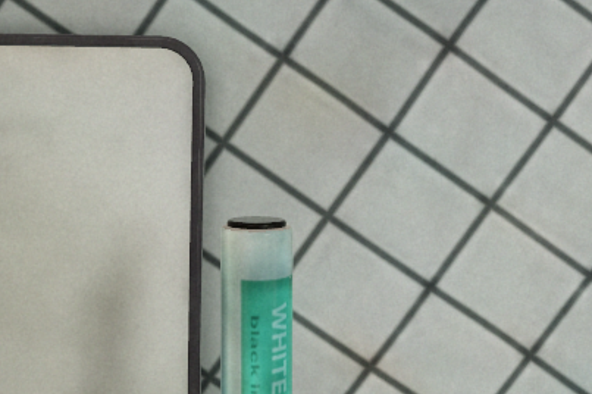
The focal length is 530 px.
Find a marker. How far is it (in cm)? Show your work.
Position in the image: (263, 384)
Endpoints: (220, 392), (292, 392)
Size in the image = 292 - 220 = 72 px
True size ≈ 1.5 cm
Depth = focal length · true size / size in the image = 530 · 1.5 / 72 = 11.0 cm
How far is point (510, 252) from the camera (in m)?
0.199
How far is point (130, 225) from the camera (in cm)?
19.0
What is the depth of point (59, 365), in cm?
19.4
